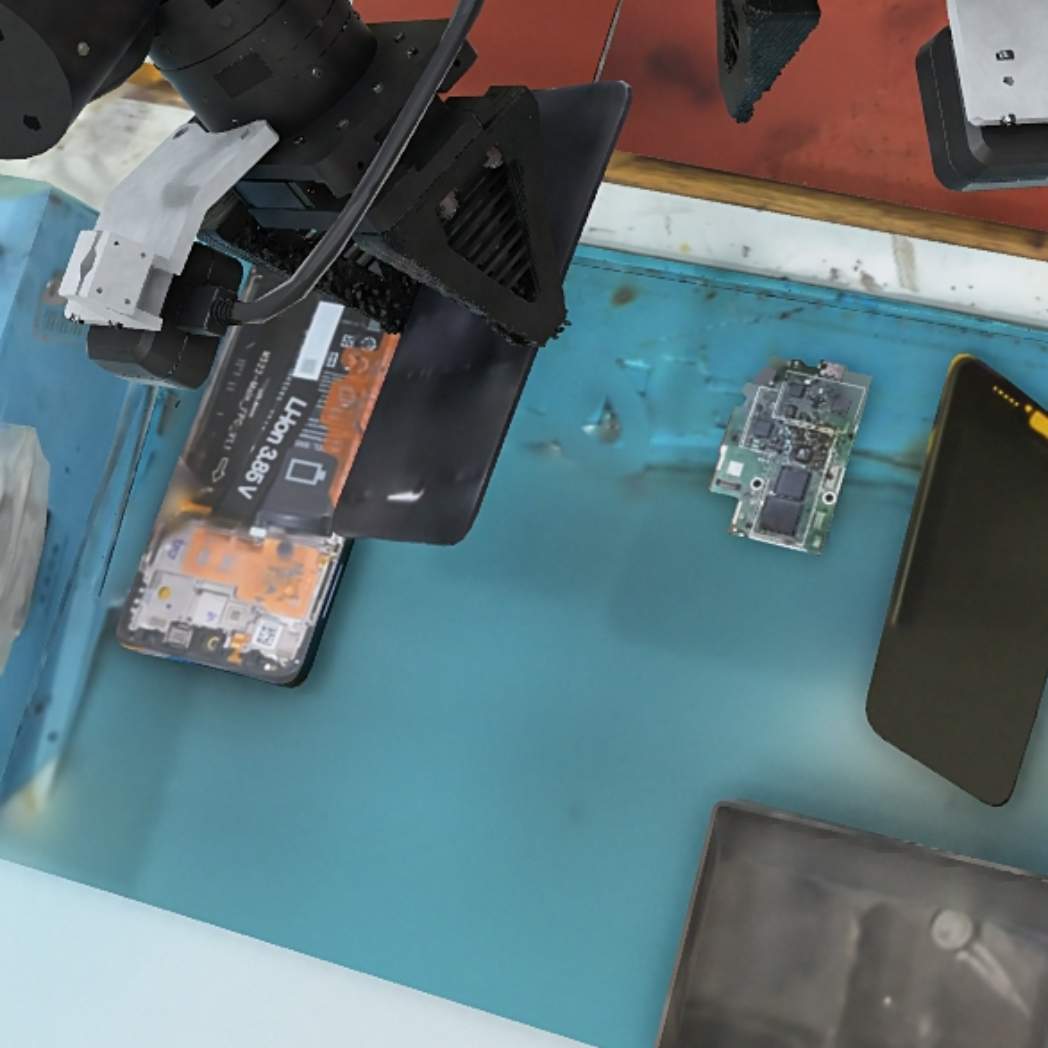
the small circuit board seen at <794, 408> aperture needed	0.046 m.
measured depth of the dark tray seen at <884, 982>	0.788 m.
